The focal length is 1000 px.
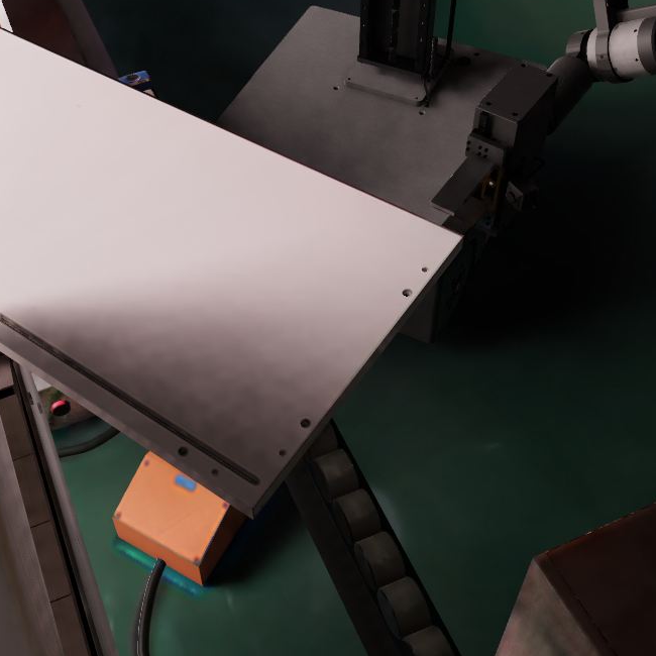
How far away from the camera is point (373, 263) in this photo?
2.989 feet

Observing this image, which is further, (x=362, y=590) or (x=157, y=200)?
(x=157, y=200)

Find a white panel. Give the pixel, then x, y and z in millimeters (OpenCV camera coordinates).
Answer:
[87, 171], at (-244, -159, 983)

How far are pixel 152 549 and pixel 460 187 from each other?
103.6 centimetres

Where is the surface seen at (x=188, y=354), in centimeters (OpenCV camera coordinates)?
(-12.0, 2.3, 85.0)

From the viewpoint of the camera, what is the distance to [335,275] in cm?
90.3

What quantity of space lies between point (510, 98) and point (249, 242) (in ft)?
0.917

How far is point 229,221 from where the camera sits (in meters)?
0.942

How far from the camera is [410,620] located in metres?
0.747

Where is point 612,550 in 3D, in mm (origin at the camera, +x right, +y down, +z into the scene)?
(317, 248, 1203)

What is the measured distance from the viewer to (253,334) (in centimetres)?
86.3

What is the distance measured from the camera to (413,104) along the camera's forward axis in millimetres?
1993

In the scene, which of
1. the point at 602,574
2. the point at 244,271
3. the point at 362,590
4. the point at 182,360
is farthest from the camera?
the point at 602,574

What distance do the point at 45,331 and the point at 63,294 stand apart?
0.141ft

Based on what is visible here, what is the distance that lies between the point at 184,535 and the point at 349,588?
92.2 centimetres

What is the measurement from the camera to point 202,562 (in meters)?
1.682

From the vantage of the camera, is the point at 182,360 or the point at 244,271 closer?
the point at 182,360

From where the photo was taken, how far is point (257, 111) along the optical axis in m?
1.989
